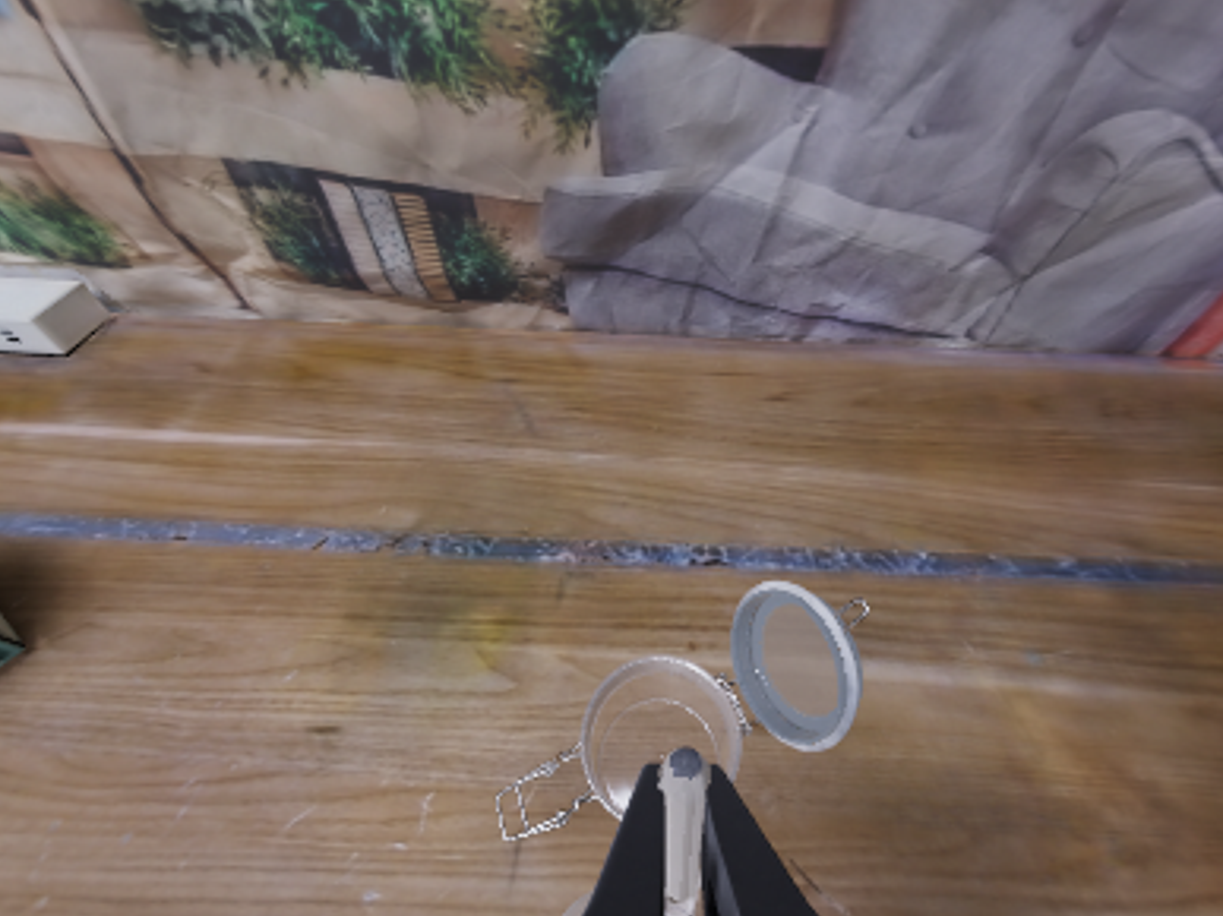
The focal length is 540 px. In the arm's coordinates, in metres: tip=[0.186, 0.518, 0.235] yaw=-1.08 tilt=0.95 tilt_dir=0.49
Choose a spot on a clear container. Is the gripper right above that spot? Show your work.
Clear container: at (690, 709)
Going straight down, the gripper lands at: (660, 861)
Error right in the picture ≈ 0.020 m
Error up in the picture ≈ 0.079 m
Picture right, in the arm's axes = (cos(yaw), sin(yaw)) = (cos(-1.08), sin(-1.08)) = (0.471, -0.882)
Picture up, in the arm's axes = (-sin(yaw), cos(yaw)) = (0.882, 0.471)
Move = error right · picture right + error up · picture up = 0.020 · (0.471, -0.882) + 0.079 · (0.882, 0.471) = (0.079, 0.020) m
Goal = tip + move = (0.186, 0.518) + (0.079, 0.020) = (0.265, 0.538) m
Length of the move = √(0.079² + 0.020²) = 0.081 m
Lined up (within 0.02 m)? 0.081 ≥ 0.02, so no
